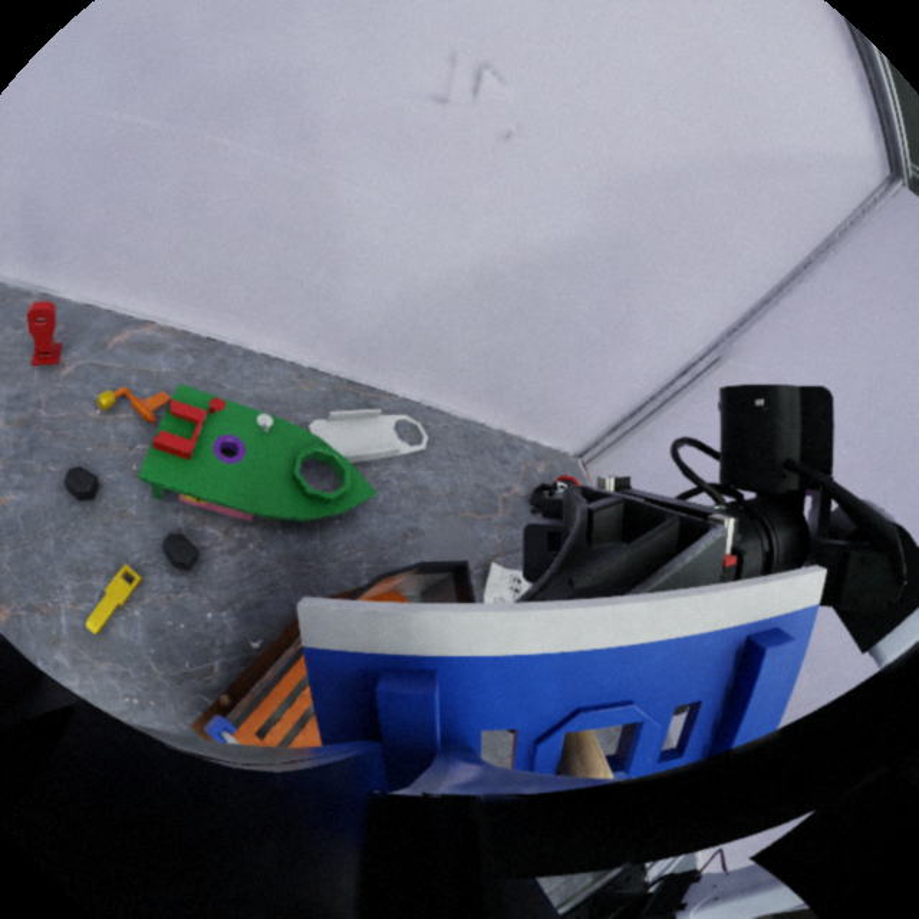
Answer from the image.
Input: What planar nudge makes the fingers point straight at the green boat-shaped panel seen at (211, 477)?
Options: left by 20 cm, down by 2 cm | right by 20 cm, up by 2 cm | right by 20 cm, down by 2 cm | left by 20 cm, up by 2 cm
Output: left by 20 cm, up by 2 cm
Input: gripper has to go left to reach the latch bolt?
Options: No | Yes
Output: Yes
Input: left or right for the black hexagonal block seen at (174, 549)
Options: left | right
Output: left
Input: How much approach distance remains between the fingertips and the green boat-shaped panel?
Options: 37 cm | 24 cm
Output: 24 cm
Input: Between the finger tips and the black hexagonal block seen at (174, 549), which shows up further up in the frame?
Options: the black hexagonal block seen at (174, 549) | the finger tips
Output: the black hexagonal block seen at (174, 549)
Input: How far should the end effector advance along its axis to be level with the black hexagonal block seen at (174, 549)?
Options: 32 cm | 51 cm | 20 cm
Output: 20 cm
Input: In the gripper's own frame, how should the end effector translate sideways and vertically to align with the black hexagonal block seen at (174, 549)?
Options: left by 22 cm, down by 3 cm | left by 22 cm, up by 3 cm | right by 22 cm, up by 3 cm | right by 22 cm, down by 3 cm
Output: left by 22 cm, down by 3 cm
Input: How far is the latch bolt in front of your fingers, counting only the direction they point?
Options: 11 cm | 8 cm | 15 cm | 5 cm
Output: 15 cm
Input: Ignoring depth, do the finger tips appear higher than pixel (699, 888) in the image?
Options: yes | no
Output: yes
